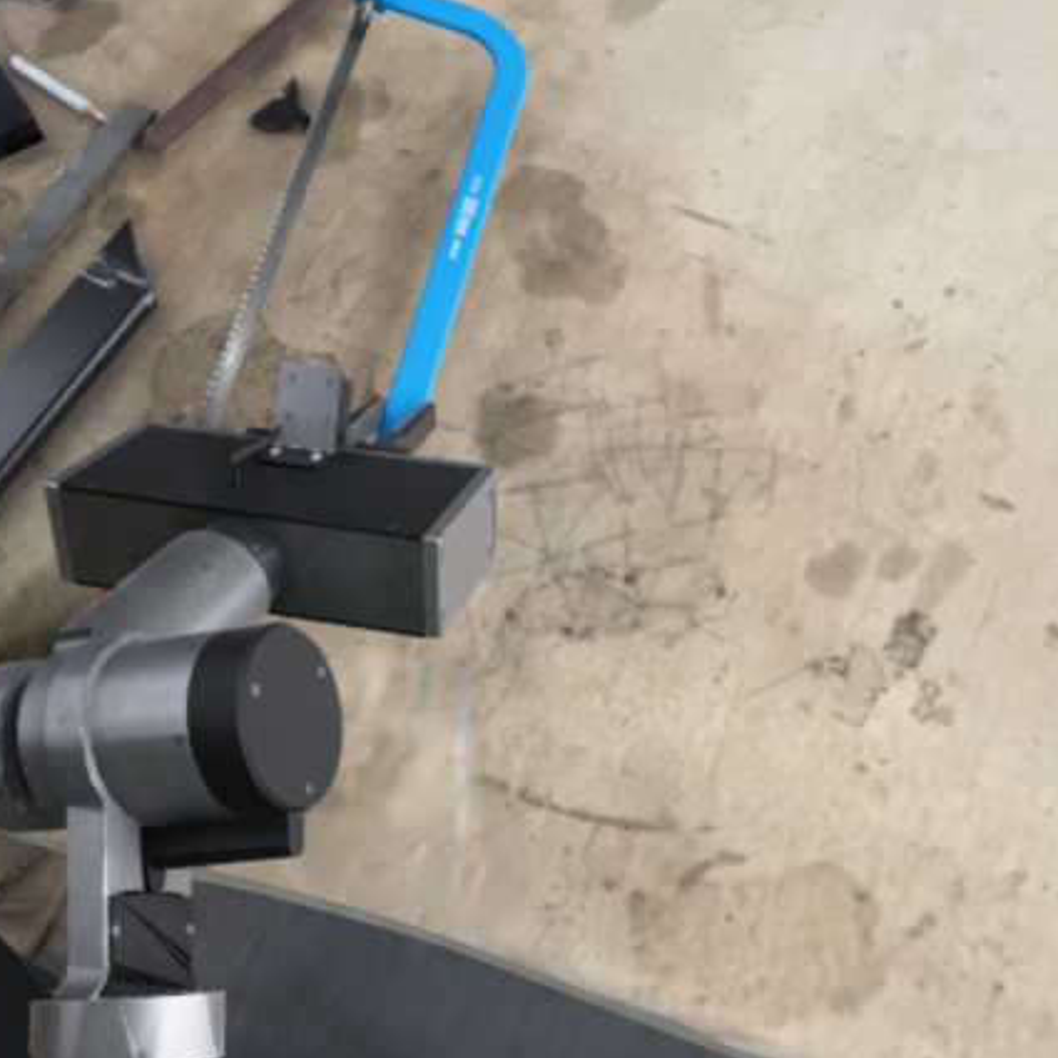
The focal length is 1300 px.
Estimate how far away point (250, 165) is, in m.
0.78
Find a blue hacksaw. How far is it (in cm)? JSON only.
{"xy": [506, 103], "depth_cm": 72.9}
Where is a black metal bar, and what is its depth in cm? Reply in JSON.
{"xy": [31, 374], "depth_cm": 69.6}
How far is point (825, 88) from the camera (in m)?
0.82
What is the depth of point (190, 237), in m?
0.76
